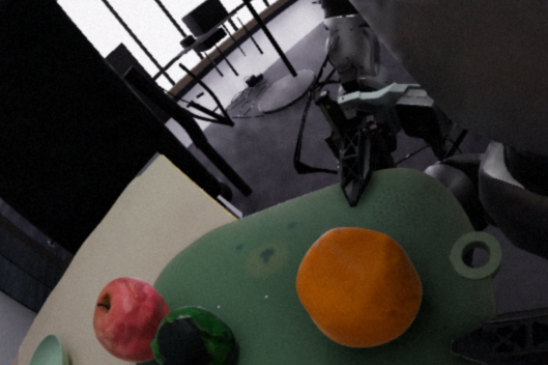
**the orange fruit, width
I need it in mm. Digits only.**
58

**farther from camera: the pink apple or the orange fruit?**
pink apple

